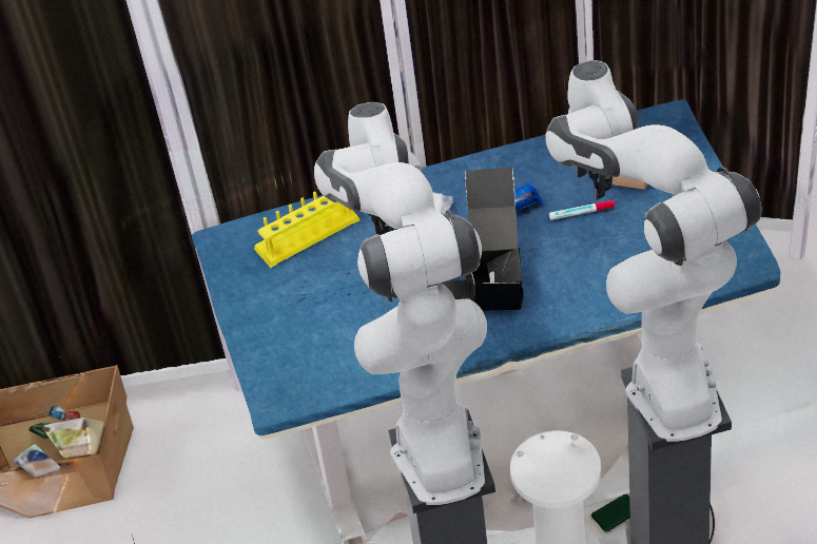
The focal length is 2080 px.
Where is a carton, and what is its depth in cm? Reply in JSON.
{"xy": [41, 455], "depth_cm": 501.2}
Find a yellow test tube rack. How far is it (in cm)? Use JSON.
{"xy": [325, 227], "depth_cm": 466.8}
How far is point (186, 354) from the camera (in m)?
5.197
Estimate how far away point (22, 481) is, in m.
5.042
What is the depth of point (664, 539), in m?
4.595
